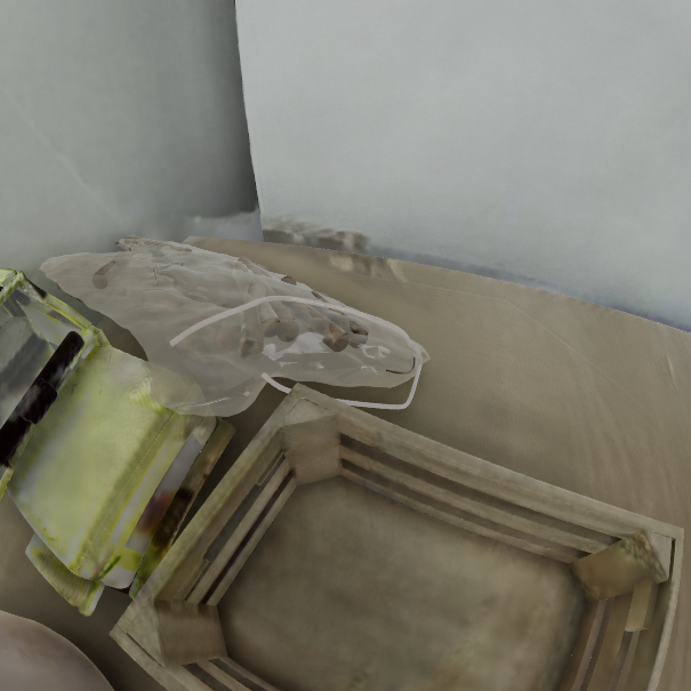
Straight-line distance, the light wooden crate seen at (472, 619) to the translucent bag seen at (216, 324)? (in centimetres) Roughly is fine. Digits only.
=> 17
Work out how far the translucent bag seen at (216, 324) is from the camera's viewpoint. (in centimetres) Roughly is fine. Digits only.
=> 15
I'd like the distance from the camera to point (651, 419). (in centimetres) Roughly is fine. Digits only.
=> 17
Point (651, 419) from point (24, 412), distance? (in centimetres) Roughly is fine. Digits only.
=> 34
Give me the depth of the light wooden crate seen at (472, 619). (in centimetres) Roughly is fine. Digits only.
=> 11
